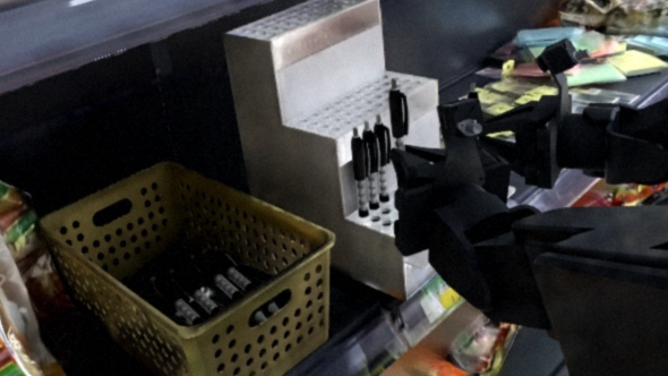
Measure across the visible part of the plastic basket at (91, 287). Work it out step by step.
Actual span ≈ 19.4 cm
Opposite edges: (124, 347), (253, 197)
Apparent span = √((253 - 124)² + (347 - 197)²) = 198 px
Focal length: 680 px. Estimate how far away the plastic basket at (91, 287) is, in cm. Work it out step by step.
Distance = focal length × actual span / apparent span = 680 × 19.4 / 198 = 66.6 cm
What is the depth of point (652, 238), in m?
0.255
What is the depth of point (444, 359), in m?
0.902
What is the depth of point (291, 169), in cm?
73.6
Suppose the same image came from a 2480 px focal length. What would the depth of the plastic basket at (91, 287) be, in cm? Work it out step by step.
Distance = focal length × actual span / apparent span = 2480 × 19.4 / 198 = 243.0 cm
